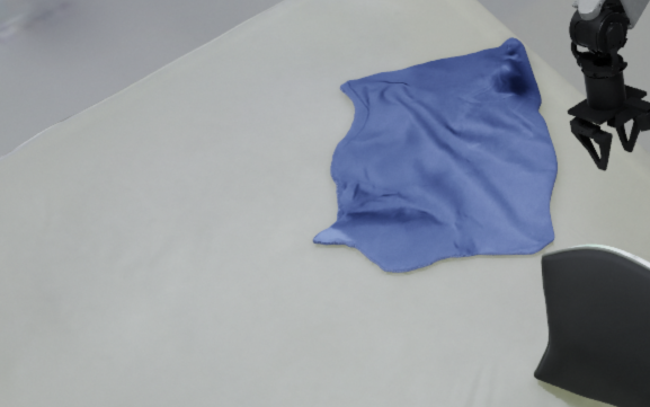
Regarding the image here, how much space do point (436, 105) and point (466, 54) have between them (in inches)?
5.38

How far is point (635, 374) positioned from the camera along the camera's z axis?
3.88 m

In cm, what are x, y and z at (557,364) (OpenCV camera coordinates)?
(36.1, 25.1, 399.1)

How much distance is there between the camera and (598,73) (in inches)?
145.73

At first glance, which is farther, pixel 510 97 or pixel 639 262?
pixel 510 97

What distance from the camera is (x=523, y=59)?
14.829 feet

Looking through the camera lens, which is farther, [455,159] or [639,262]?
[455,159]

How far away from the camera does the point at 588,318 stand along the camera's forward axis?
151.22 inches

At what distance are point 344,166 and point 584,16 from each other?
0.80 metres

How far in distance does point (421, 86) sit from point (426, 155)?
16.0 cm

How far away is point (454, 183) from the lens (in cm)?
433.1

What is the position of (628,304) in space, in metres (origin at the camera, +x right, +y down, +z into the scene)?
(0.447, 0.150, 3.781)

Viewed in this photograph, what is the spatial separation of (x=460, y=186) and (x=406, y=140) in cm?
13.7

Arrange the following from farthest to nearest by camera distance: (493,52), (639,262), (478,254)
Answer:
(493,52)
(478,254)
(639,262)

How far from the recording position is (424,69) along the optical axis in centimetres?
450.6

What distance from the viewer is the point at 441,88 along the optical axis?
4.47 m

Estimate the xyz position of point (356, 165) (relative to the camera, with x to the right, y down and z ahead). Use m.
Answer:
(0.054, -0.065, 4.361)

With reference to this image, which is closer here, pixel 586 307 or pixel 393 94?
pixel 586 307

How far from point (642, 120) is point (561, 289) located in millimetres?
314

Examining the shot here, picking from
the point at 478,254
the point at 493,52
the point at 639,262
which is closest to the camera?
the point at 639,262

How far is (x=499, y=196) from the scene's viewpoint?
14.165 ft

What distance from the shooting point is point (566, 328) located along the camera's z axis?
153.01 inches

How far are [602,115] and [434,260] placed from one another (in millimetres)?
605
